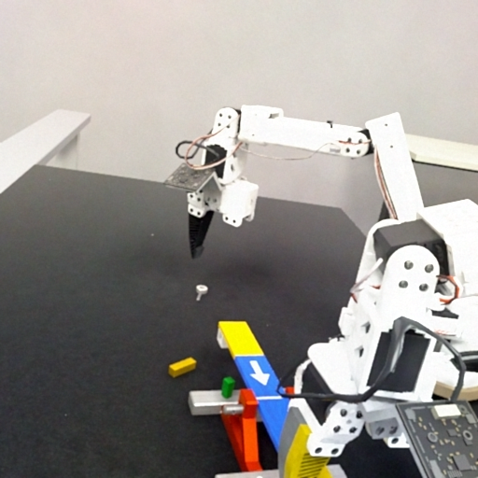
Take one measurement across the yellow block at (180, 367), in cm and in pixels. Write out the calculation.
Physical size ~ 2.7 cm
Endpoints: (169, 372), (195, 361)
Apparent size = sqrt((195 - 169)**2 + (372 - 361)**2) = 28 px
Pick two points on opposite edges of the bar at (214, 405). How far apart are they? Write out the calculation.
Physical size ~ 1.9 cm
Endpoints: (214, 391), (214, 414)
Apparent size = 414 - 391 = 23 px
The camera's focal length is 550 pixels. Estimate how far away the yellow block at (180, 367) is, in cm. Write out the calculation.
Depth = focal length * physical size / apparent size = 550 * 2.7 / 28 = 53.0 cm
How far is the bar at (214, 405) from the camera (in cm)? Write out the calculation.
Depth = focal length * physical size / apparent size = 550 * 1.9 / 23 = 45.4 cm
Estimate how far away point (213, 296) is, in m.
0.660
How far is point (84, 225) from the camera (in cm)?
80.8
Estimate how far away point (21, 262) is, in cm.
65.6
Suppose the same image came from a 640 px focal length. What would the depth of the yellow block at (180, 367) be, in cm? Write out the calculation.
Depth = focal length * physical size / apparent size = 640 * 2.7 / 28 = 61.7 cm
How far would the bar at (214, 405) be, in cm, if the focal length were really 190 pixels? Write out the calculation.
Depth = focal length * physical size / apparent size = 190 * 1.9 / 23 = 15.7 cm
